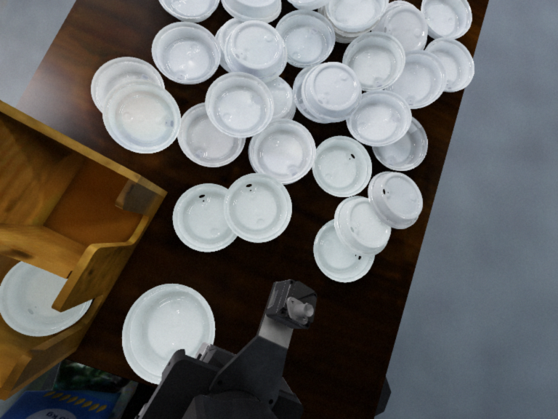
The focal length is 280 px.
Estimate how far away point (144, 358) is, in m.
0.274
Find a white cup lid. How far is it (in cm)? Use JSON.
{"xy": [200, 222], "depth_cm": 38.0}
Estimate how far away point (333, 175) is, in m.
0.415
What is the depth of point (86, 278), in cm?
27.4
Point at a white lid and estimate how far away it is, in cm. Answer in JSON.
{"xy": [323, 97], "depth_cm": 38.8}
